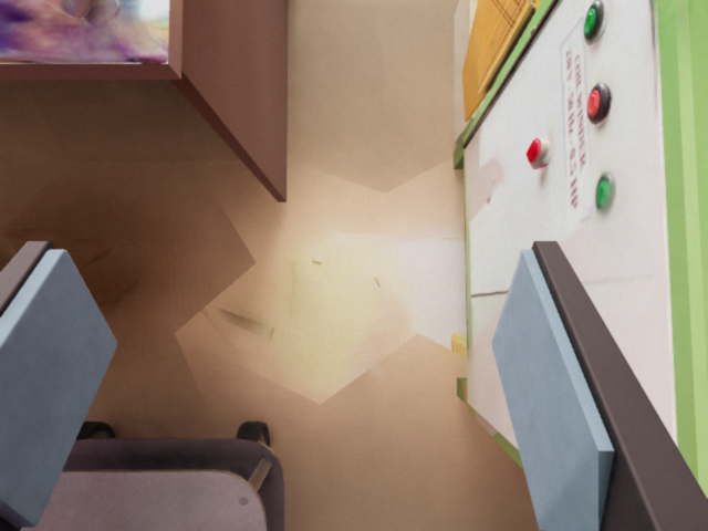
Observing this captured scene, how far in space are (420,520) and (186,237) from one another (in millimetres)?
835

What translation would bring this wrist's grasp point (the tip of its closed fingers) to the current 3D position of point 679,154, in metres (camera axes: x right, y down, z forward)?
(0.222, -0.079, 0.213)

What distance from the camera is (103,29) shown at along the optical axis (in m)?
0.391

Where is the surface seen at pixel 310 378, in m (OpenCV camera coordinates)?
(-0.100, 0.259, 1.099)

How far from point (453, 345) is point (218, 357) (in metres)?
0.538

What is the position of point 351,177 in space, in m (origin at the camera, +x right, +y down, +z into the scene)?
(-0.006, -0.206, 1.128)

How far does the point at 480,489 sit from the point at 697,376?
35.12 inches

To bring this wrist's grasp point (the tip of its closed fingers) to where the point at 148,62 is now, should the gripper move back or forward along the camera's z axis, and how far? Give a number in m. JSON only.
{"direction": "forward", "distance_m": 0.291}

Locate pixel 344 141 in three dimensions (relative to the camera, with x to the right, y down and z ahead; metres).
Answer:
(-0.022, -0.293, 1.135)

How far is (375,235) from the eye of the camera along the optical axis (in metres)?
1.118

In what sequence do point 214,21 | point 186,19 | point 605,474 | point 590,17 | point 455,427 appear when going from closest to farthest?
1. point 605,474
2. point 590,17
3. point 186,19
4. point 214,21
5. point 455,427

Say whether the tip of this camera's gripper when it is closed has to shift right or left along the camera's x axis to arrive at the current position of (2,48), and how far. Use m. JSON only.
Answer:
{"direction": "left", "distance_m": 0.275}

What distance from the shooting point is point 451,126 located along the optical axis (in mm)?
1132

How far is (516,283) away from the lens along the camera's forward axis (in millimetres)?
91

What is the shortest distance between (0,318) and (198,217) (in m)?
1.105

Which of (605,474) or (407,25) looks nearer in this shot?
(605,474)

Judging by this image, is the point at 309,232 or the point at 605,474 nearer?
the point at 605,474

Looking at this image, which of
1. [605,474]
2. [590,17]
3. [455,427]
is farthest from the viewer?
[455,427]

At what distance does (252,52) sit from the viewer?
78.4cm

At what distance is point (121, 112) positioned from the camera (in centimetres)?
115.0

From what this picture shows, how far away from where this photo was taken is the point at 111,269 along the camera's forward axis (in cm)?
112.5

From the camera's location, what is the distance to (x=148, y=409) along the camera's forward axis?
43.34 inches

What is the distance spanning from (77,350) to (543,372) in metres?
0.084

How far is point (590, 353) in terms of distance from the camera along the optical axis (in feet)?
0.228

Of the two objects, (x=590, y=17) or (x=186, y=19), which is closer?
(x=590, y=17)

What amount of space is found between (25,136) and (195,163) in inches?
16.30

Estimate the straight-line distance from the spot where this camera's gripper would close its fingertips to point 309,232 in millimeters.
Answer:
1031
